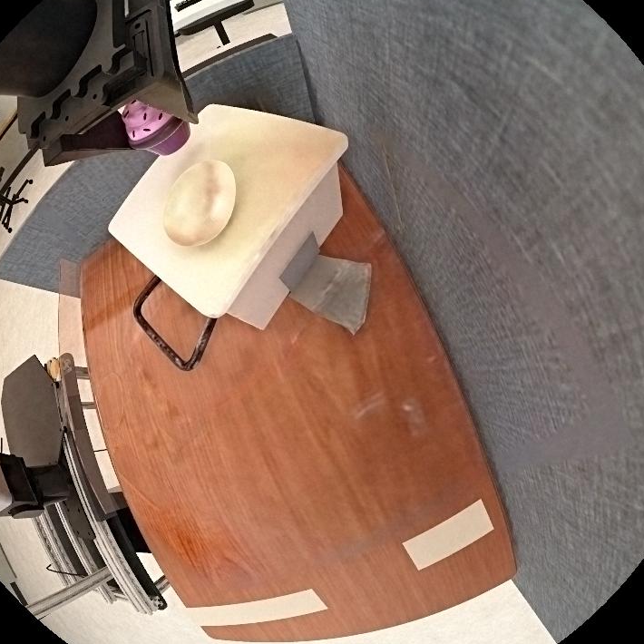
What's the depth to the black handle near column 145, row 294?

22.7 centimetres

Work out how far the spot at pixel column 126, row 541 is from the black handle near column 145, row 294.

39.6 centimetres

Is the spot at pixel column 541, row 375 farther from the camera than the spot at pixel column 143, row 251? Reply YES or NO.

NO

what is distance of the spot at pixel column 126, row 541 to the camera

27.1 centimetres

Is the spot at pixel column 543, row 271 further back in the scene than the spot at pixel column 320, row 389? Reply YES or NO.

NO

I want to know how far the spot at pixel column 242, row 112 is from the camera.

18.0 centimetres

